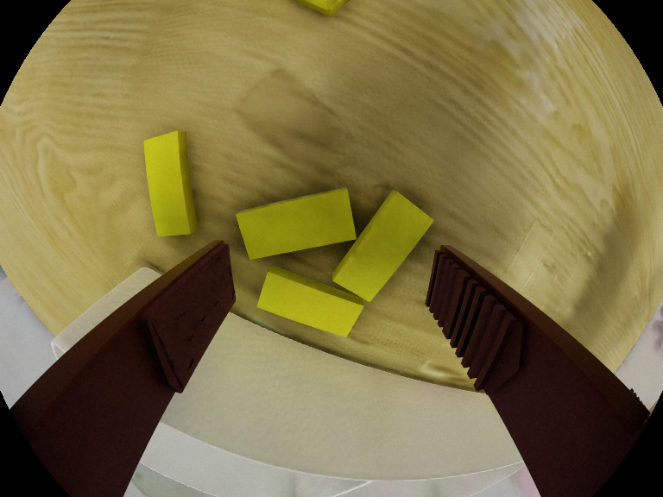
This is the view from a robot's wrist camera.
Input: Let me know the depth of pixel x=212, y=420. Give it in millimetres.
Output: 63 millimetres.
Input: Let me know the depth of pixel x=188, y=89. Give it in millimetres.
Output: 80 millimetres.
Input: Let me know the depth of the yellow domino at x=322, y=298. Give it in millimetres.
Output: 107 millimetres.
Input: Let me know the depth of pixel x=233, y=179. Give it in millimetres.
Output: 96 millimetres.
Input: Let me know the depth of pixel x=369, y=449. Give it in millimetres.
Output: 78 millimetres.
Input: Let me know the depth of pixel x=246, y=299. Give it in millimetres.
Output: 116 millimetres.
